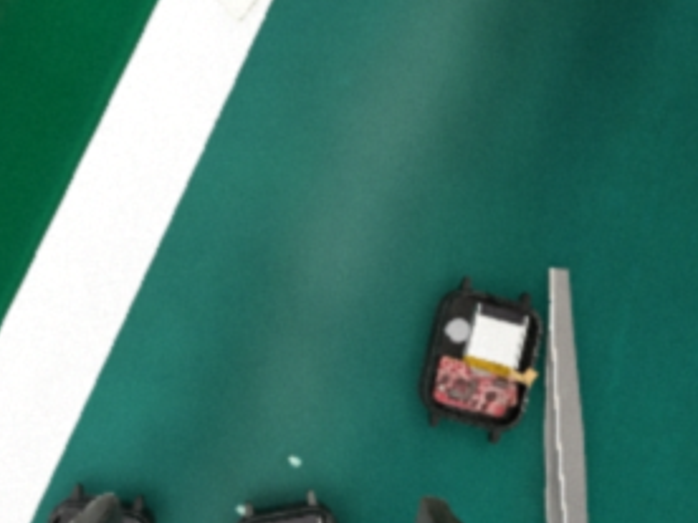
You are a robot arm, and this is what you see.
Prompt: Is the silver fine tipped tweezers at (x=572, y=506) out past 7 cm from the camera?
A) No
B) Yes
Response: B

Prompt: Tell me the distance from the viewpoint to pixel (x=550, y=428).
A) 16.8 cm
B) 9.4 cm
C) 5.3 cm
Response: A

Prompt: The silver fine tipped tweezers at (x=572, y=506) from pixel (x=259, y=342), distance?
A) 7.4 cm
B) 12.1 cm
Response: B

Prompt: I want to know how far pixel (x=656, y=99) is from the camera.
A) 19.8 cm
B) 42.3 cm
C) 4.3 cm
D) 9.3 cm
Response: A

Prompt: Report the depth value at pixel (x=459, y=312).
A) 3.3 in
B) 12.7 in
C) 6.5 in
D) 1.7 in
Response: C

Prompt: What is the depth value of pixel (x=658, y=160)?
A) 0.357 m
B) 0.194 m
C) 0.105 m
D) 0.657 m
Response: B

